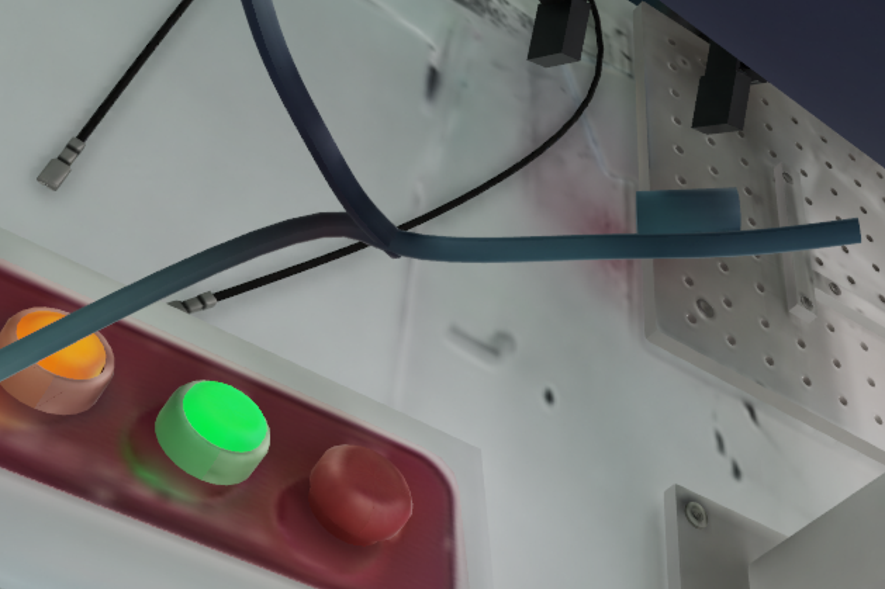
What's the red push button @ 358,488's width in millimetres? The red push button @ 358,488: about 32 mm.
From where this photo was taken, how far away is the red push button @ 358,488 in millimetres? Roughly 406 mm.
Compute the depth of the green button @ 248,426 in camera coordinates. Use millimetres. The green button @ 248,426 sits about 402 mm away.
what's the real distance the red push button @ 358,488 to the green button @ 248,426
Use millimetres. Looks like 37 mm.
